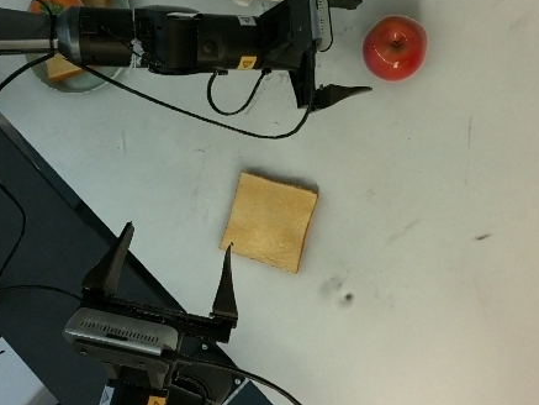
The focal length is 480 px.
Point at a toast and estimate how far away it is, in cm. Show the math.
Pixel: (255, 219)
Endpoints: (258, 260), (280, 183)
Size in pixels = sqrt((280 - 258)^2 + (260 - 183)^2) = 80 px
Real size: about 11.1 cm
Depth = focal length * real size / size in pixels = 480 * 11.1 / 80 = 66.6 cm
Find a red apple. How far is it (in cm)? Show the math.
Pixel: (407, 43)
Endpoints: (373, 26), (417, 70)
Size in pixels = sqrt((417 - 373)^2 + (70 - 26)^2) = 62 px
Real size: about 7.7 cm
Depth = focal length * real size / size in pixels = 480 * 7.7 / 62 = 59.6 cm
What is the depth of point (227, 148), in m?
0.68
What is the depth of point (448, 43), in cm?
62.3
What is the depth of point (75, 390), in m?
0.73
